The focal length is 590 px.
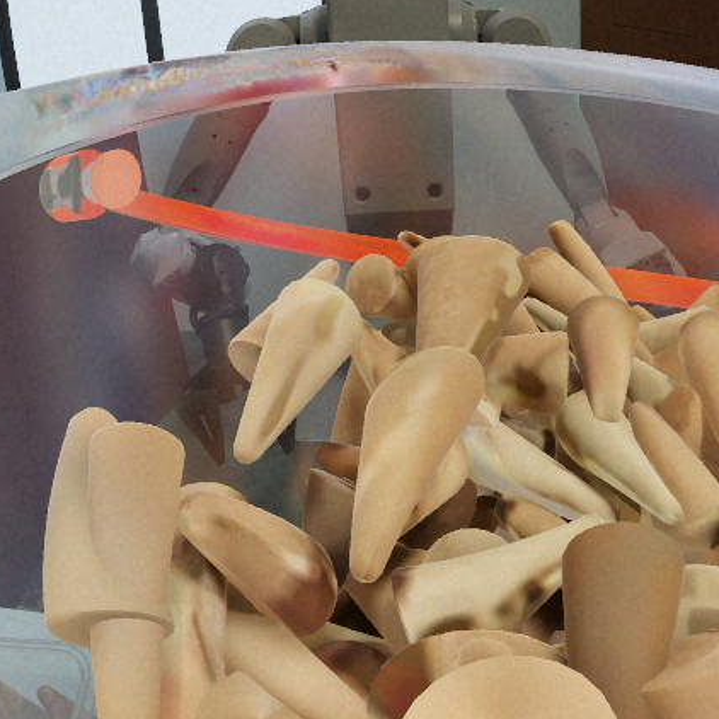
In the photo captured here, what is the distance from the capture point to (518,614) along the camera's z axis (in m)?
0.082

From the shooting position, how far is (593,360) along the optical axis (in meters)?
0.122

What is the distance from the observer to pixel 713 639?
58mm

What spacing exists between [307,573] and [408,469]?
0.097 feet

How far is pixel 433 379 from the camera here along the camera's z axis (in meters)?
0.077

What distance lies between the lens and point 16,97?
74 millimetres

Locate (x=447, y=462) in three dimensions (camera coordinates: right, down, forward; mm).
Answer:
(16, 18, 102)

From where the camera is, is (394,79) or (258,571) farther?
(394,79)

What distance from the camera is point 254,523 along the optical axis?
81 mm

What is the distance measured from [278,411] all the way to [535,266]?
0.091 metres

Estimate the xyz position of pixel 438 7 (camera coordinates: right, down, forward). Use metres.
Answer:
(0.112, -0.557, 0.807)

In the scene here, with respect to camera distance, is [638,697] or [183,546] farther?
[183,546]

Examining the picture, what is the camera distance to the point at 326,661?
0.289ft

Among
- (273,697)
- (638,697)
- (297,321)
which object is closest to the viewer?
(638,697)

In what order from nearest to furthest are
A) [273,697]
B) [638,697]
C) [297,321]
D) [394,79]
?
[638,697] < [273,697] < [297,321] < [394,79]

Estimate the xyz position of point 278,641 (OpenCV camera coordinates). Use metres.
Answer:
(-0.013, 0.042, 0.080)

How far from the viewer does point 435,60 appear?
0.460 ft

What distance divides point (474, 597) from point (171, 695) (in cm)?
4.8

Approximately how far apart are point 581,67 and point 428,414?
12.3cm

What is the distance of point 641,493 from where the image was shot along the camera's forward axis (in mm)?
91

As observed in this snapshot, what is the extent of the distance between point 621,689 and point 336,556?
2.63 inches

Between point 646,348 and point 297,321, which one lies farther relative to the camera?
point 646,348
